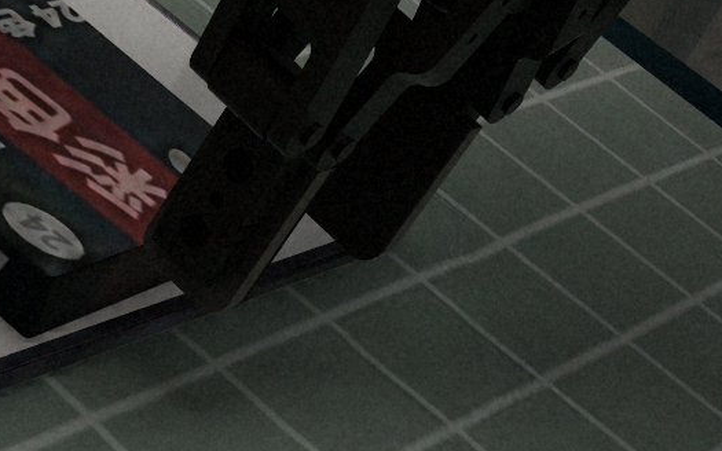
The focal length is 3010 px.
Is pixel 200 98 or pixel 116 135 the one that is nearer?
pixel 116 135

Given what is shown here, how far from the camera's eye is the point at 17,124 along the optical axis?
1.978 feet

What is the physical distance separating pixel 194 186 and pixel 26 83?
8.4 centimetres

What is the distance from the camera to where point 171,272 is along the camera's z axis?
563mm

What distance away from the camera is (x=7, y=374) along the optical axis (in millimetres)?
553

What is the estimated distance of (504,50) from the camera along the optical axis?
23.02 inches

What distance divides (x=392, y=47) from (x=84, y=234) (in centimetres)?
8.2

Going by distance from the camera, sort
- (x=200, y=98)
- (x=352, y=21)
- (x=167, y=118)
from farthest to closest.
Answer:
(x=200, y=98) → (x=167, y=118) → (x=352, y=21)

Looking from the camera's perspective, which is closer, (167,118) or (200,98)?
(167,118)

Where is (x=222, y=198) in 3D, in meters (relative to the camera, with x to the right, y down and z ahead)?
(-0.025, -0.005, 0.551)

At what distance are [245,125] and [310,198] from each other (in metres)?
0.020

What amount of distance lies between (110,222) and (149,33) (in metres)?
0.130

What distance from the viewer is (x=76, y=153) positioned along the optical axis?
1.986 ft

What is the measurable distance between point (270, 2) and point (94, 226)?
82 millimetres

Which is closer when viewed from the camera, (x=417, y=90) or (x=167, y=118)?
(x=417, y=90)

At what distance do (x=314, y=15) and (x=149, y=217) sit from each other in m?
0.105

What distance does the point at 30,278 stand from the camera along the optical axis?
561 mm

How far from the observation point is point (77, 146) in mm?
608

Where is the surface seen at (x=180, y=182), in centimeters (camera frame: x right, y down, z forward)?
(-3.3, -0.8, 55.8)

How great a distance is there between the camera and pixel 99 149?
2.008 ft

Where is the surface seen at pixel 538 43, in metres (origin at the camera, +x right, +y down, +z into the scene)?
(0.034, -0.035, 0.578)

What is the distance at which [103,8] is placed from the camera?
70.9 centimetres

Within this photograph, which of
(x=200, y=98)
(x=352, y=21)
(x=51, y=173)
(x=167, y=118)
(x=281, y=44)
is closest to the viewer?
(x=352, y=21)
